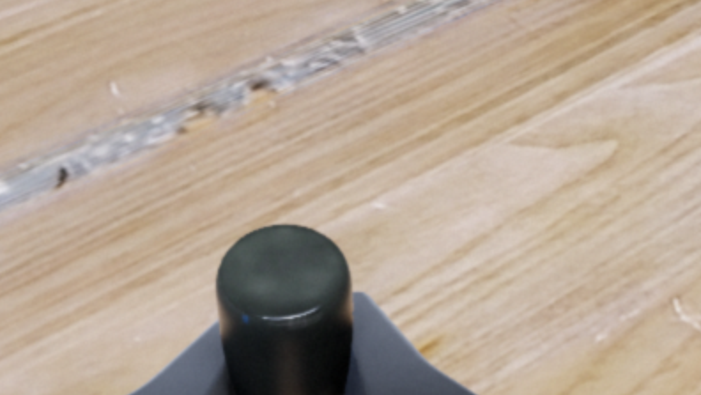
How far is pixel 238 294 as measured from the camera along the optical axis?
0.10 m

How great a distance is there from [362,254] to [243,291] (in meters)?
0.23

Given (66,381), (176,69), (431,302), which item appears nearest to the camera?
(66,381)

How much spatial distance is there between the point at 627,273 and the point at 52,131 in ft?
0.69

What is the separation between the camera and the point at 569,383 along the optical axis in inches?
11.64

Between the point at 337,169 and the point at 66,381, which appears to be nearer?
the point at 66,381

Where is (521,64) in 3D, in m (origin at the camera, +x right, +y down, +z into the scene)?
(0.068, -0.053, 0.398)

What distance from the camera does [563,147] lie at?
365 mm

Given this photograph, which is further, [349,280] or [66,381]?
[66,381]

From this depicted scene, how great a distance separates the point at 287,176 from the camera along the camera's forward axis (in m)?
0.35

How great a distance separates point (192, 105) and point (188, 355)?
27.7 centimetres

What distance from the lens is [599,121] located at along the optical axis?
1.231 ft

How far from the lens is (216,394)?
0.10 m

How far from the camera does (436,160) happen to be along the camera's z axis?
36.0cm

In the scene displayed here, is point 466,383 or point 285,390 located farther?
point 466,383

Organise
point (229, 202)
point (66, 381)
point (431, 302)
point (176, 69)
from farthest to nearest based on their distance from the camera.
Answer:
point (176, 69) > point (229, 202) > point (431, 302) > point (66, 381)

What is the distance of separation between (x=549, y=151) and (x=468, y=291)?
73 mm

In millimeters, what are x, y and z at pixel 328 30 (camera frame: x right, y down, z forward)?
(-9, -68, 412)

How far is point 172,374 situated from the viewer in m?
0.10

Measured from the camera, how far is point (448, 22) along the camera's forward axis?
0.42m

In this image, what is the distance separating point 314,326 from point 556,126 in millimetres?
290

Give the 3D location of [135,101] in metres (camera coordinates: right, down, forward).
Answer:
(-0.082, -0.037, 0.380)
